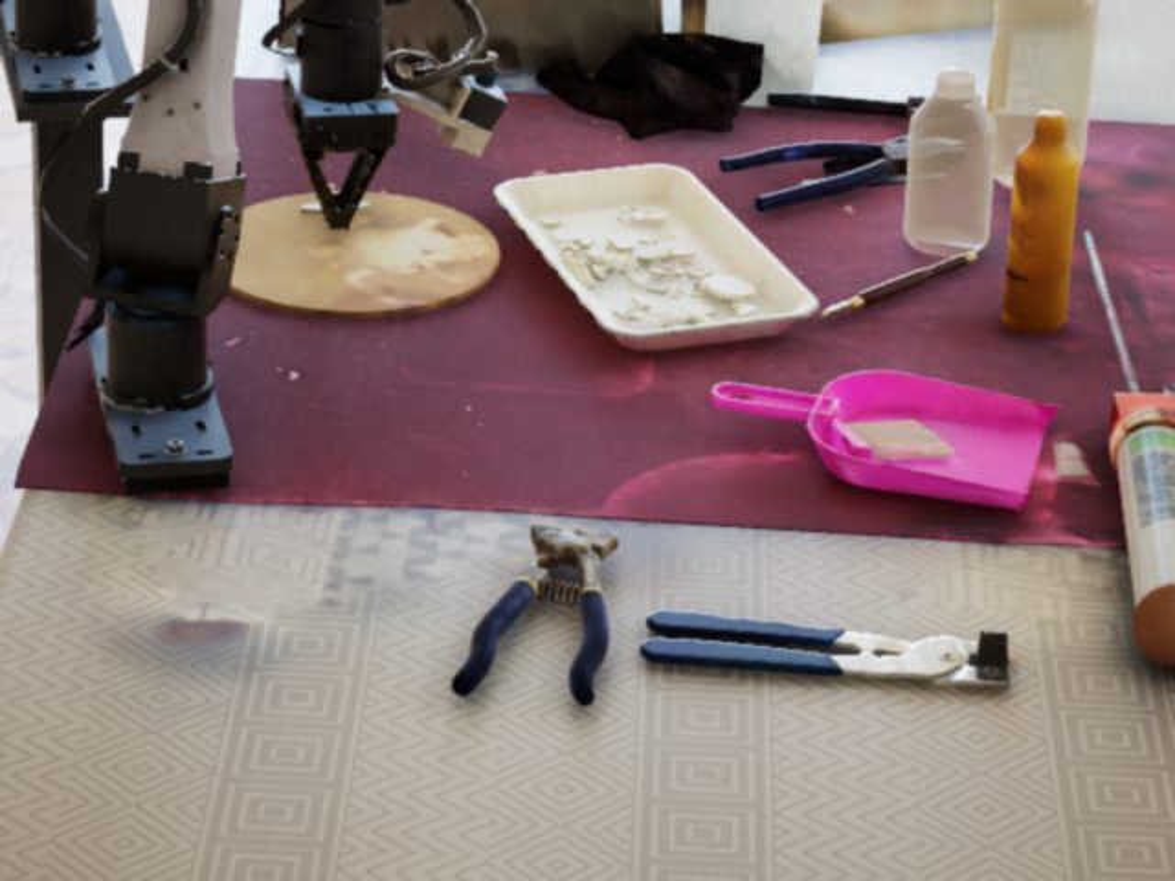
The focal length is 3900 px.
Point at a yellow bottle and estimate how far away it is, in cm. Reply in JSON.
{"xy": [1030, 279], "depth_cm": 260.2}
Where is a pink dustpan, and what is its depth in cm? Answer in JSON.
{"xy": [988, 472], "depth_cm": 242.8}
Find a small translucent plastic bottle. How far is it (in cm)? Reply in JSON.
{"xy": [959, 140], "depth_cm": 268.9}
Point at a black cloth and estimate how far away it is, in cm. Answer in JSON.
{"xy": [637, 94], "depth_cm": 294.1}
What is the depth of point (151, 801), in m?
2.05
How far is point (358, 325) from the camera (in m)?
2.59
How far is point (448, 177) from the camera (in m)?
2.83
